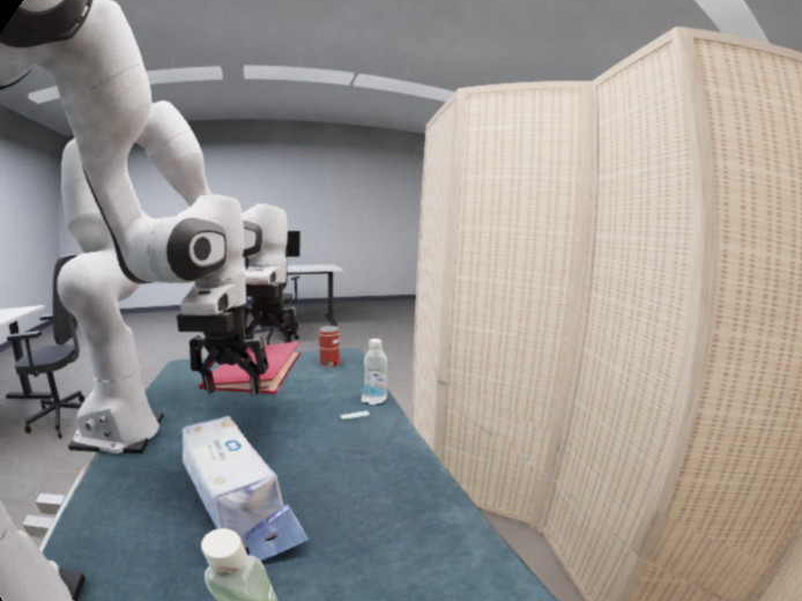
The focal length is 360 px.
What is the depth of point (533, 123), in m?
1.068
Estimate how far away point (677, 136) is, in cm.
63.5
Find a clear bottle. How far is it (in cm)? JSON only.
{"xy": [374, 390], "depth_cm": 85.8}
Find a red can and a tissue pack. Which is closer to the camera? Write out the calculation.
Red can: pixel (325, 353), depth ≈ 108.2 cm
Tissue pack: pixel (240, 481), depth ≈ 38.1 cm
Depths: 38.1 < 108.2
Closer: tissue pack
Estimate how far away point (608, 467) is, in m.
0.924
